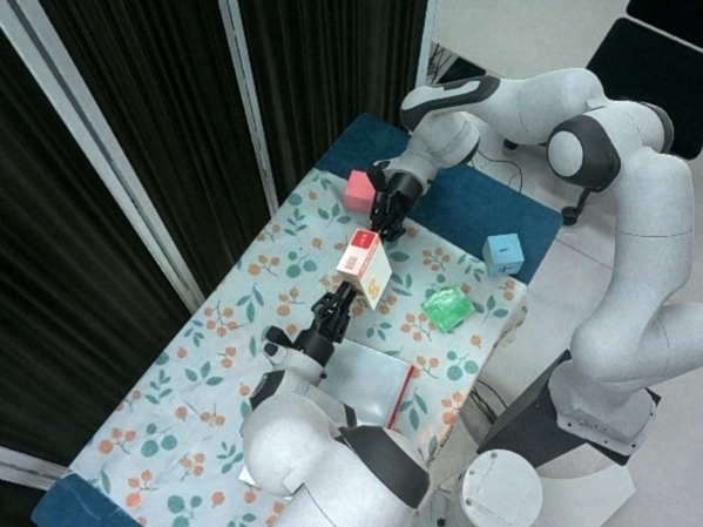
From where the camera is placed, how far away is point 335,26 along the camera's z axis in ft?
5.262

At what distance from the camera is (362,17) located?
1.635 m

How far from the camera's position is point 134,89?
113.0 centimetres

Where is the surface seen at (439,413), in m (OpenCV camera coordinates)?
(0.183, 0.313, 1.304)

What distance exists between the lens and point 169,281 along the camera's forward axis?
153.5 centimetres

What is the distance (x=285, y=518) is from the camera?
66.4cm

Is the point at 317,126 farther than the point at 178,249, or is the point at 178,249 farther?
the point at 317,126

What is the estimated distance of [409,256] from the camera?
4.790 ft

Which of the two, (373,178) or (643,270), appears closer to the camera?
(643,270)

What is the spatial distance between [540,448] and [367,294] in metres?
0.657

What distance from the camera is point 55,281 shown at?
1156mm

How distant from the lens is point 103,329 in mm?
1367

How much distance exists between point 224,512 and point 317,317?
0.429 m

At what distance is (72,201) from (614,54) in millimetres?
1738

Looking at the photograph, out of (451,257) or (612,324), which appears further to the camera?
(451,257)

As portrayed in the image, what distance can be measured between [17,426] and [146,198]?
19.98 inches

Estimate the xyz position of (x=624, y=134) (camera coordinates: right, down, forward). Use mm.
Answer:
(401, -189, 920)

